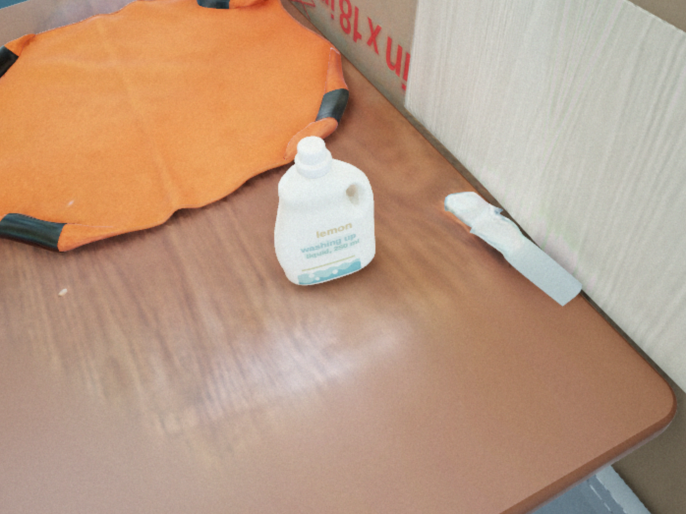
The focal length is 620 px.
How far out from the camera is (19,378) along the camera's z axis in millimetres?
347

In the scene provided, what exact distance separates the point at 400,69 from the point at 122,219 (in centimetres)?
22.6

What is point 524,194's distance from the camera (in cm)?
37.2

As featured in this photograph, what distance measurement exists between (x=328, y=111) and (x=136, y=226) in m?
0.162

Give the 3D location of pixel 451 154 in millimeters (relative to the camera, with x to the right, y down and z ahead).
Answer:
(76, -72, 435)

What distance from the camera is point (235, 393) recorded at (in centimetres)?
33.0

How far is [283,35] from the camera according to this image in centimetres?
54.8

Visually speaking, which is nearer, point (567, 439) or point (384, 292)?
point (567, 439)

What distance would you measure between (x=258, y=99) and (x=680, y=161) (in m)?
0.319

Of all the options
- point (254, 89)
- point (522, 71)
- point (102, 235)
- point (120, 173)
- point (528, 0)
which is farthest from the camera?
point (254, 89)

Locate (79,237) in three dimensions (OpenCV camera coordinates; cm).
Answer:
(-16.9, -1.3, 39.8)

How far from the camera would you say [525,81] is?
338 millimetres

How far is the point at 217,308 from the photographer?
367 mm

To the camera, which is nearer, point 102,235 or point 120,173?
point 102,235

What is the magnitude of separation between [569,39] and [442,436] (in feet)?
0.667

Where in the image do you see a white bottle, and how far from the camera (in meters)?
[335, 220], 0.332 meters

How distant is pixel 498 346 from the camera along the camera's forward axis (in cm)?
33.4

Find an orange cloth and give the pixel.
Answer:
[117,95]

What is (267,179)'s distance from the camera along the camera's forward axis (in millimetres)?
435
